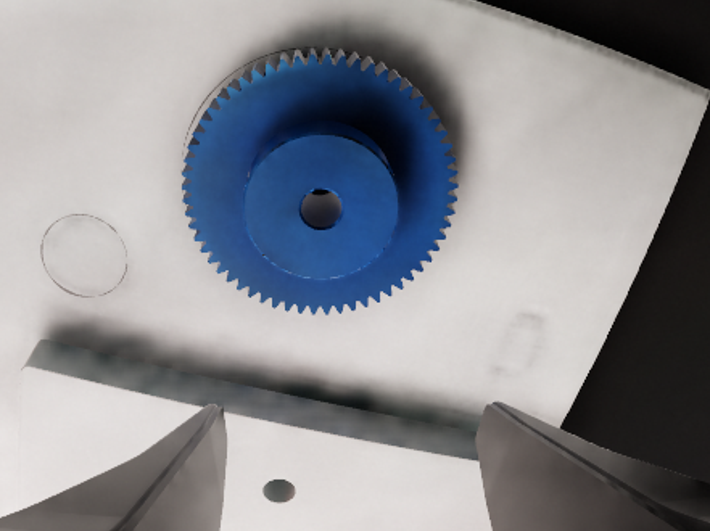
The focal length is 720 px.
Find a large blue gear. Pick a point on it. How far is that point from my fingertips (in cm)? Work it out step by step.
Where the fingertips would meet: at (354, 421), depth ≈ 12.9 cm
Large blue gear: at (366, 242), depth ≈ 15.4 cm
Forward = object depth - fingertip depth = 15.4 - 12.9 = 2.5 cm
Right of the fingertips ≈ 0.4 cm
Down from the fingertips ≈ -3.4 cm
Straight-line distance = √(forward² + right² + down²) = √(2.5² + 0.4² + (-3.4)²) = 4.2 cm
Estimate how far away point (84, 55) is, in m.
0.15
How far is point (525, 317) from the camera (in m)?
0.19
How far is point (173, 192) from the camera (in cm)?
17.0
